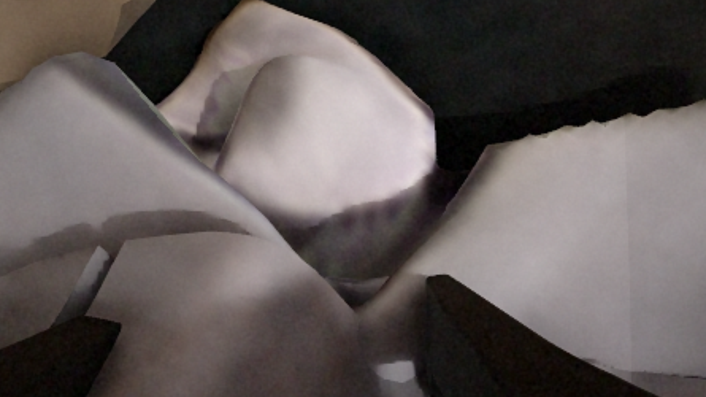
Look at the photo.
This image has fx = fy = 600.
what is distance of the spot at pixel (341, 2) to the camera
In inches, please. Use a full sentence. From the viewpoint of this photo, the spot at pixel (341, 2) is 4.4 inches away.
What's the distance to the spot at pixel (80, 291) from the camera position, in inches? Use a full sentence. Measured from the camera, the spot at pixel (80, 291) is 2.4 inches away.
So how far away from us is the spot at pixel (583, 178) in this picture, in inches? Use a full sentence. The camera sees the spot at pixel (583, 178) at a depth of 3.4 inches.
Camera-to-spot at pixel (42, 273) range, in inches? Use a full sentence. The distance between the lens and the spot at pixel (42, 273) is 2.6 inches.
